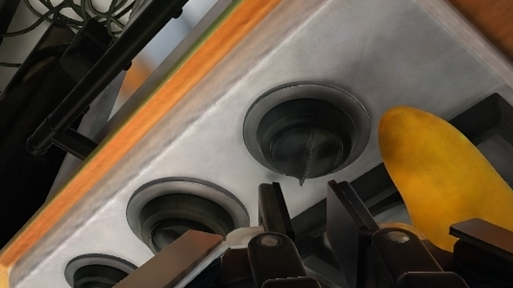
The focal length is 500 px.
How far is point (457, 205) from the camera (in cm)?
15.5
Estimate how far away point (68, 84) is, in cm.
80.9
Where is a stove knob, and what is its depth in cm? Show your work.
Pixel: (310, 154)
Edge pixels: (264, 158), (349, 115)
Size in the image = sqrt((349 - 264)**2 + (158 - 115)**2) = 95 px
Actual size ~ 3.7 cm
Depth = focal length * actual size / size in the image = 500 * 3.7 / 95 = 19.5 cm
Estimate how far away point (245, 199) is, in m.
0.229
